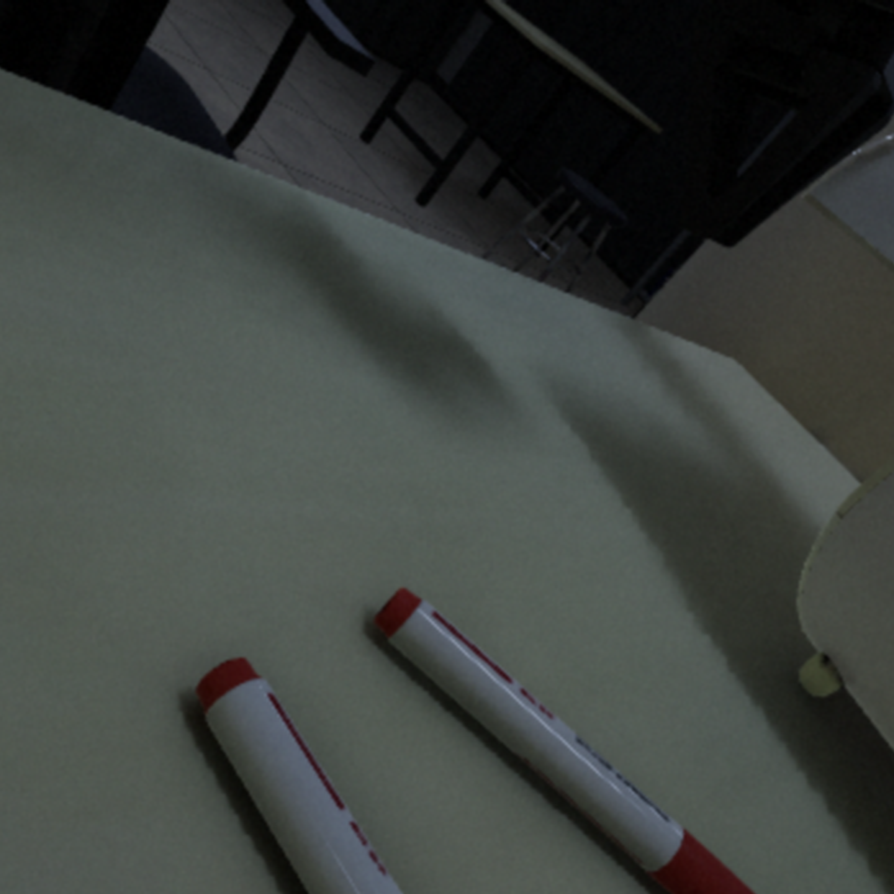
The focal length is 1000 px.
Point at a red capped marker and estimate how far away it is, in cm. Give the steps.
Location: (581, 764)
Edges: (388, 603), (672, 856)
Span in pixels = √((672 − 388)² + (856 − 603)²) = 380 px
Real span ≈ 10.2 cm
Distance from the camera = focal length × real span / span in pixels = 1000 × 10.2 / 380 = 26.8 cm
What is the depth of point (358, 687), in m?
0.264
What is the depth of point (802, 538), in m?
0.655
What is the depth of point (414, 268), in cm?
57.7
